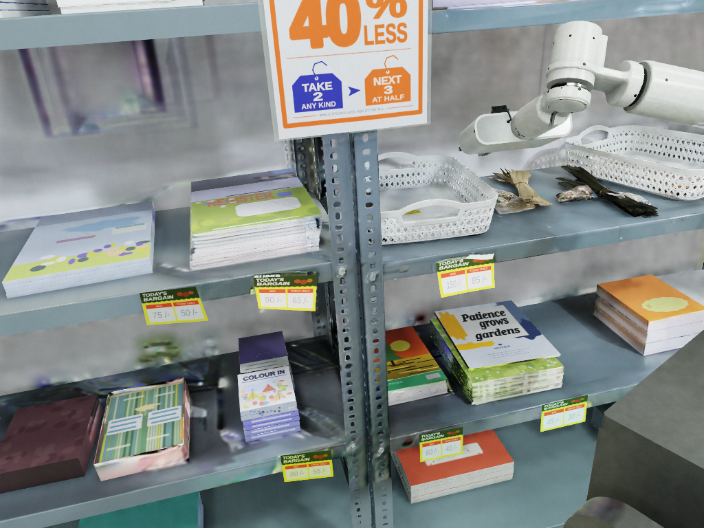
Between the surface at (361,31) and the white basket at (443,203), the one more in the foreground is the surface at (361,31).
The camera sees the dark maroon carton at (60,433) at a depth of 1037 millimeters.
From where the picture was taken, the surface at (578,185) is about 1124 millimeters away.
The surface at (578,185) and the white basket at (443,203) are 383 millimeters apart.
